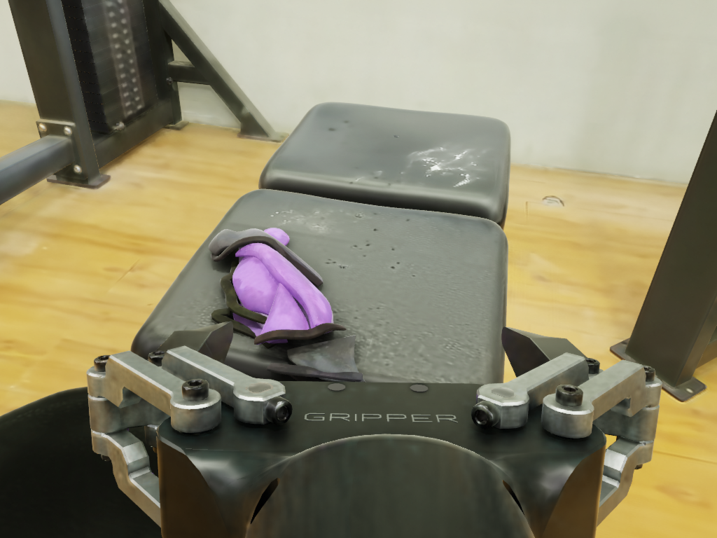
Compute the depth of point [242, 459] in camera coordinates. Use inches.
4.3 in
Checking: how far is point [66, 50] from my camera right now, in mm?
1331 mm
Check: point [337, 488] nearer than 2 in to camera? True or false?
false
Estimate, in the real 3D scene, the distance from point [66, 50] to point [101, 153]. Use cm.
27.1 cm
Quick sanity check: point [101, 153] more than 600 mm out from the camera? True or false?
true
